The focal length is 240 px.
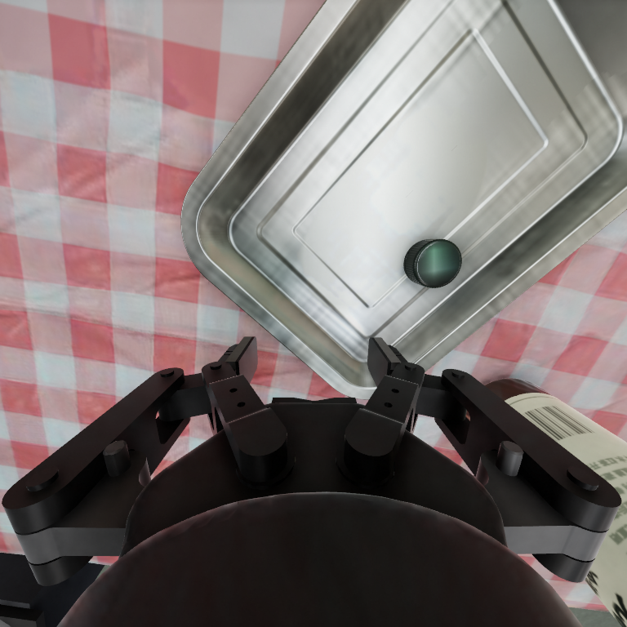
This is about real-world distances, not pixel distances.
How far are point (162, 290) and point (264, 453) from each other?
158mm

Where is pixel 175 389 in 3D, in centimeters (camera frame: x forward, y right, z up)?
(9.6, -5.6, -3.1)

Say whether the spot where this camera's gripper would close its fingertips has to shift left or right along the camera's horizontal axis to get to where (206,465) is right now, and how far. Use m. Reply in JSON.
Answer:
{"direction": "left", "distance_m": 0.026}

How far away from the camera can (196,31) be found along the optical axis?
0.128 metres

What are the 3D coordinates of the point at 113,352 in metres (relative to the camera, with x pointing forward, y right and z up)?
(0.181, -0.153, -0.030)

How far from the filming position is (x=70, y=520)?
0.053 metres

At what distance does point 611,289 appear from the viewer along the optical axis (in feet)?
0.549

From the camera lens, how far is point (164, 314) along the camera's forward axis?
174 millimetres

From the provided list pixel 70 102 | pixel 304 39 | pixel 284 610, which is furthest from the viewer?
pixel 70 102

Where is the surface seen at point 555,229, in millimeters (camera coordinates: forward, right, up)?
(143, 146, 51)

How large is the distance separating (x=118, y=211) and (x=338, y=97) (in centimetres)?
15.1

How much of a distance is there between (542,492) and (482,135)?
17.2cm

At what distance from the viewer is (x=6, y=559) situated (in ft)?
0.992

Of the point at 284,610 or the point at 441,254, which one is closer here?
the point at 284,610

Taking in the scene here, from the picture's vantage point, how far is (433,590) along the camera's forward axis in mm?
20

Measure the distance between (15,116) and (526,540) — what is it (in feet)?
0.959

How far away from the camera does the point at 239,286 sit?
148 mm

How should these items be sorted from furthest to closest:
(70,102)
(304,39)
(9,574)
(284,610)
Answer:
(9,574) > (70,102) > (304,39) > (284,610)

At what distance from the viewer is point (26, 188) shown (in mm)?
149

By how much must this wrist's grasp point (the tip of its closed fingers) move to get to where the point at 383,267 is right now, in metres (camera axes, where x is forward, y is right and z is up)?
(0.005, 0.047, 0.055)

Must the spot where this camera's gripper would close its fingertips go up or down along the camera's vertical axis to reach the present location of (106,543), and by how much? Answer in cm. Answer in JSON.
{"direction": "down", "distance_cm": 2.8}

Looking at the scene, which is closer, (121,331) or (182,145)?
(182,145)

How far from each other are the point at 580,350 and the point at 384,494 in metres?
0.226

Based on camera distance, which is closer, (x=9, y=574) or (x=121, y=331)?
(x=121, y=331)

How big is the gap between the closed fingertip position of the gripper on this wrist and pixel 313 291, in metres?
0.041

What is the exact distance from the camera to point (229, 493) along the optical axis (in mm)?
53

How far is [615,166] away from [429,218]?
4.16 inches
